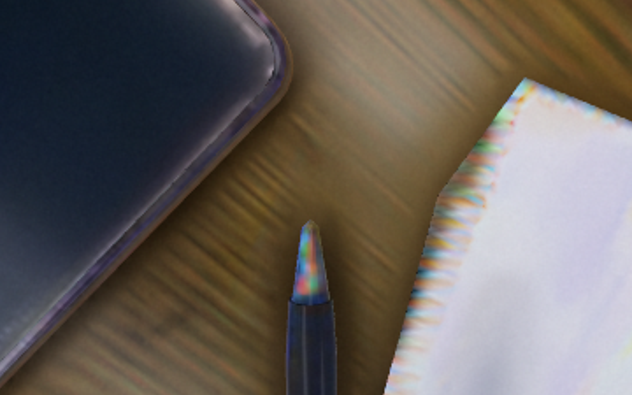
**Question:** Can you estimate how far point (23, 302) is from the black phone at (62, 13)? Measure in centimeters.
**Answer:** The segment joining the black phone at (62, 13) and point (23, 302) has a length of 6.3 centimetres.

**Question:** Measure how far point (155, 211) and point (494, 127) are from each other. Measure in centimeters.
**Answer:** The Euclidean distance from point (155, 211) to point (494, 127) measures 7.7 centimetres.

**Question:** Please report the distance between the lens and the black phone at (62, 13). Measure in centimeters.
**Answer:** Relative to the camera, the black phone at (62, 13) sits at a depth of 10.2 centimetres.

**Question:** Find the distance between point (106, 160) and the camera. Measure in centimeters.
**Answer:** The range from the camera to point (106, 160) is 10.5 centimetres.

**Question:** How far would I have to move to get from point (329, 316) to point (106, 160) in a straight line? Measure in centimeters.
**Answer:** The actual distance between point (329, 316) and point (106, 160) is close to 5.9 centimetres.

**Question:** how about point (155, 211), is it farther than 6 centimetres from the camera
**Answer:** Yes.

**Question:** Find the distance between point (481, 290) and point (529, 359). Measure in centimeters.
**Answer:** Taking depth into account, point (481, 290) and point (529, 359) are 2.2 centimetres apart.

